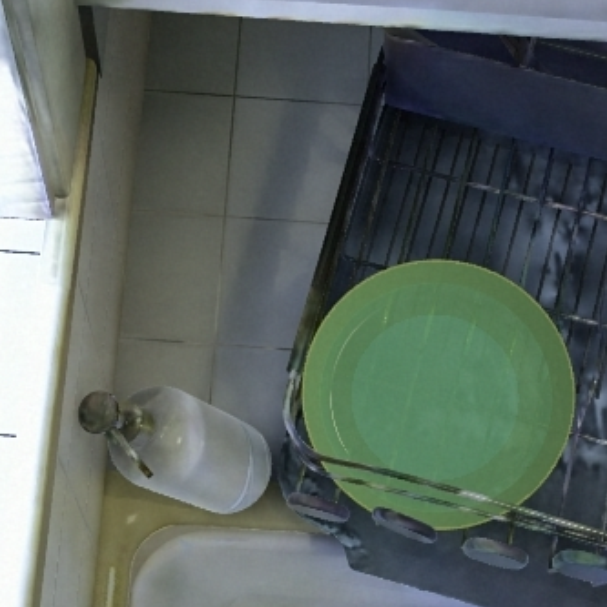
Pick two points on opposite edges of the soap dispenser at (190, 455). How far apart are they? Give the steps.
Real size ≈ 6.7 cm
Edges: (172, 497), (213, 406)
Size in pixels = sqrt((213 - 172)^2 + (497 - 406)^2) = 100 px
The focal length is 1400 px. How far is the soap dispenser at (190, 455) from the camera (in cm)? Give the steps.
Depth = focal length * real size / size in pixels = 1400 * 6.7 / 100 = 93.8 cm
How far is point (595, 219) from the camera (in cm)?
110.3
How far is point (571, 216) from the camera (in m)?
1.105
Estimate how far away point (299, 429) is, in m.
1.031
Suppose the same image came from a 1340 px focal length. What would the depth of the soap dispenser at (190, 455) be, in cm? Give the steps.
Depth = focal length * real size / size in pixels = 1340 * 6.7 / 100 = 89.8 cm
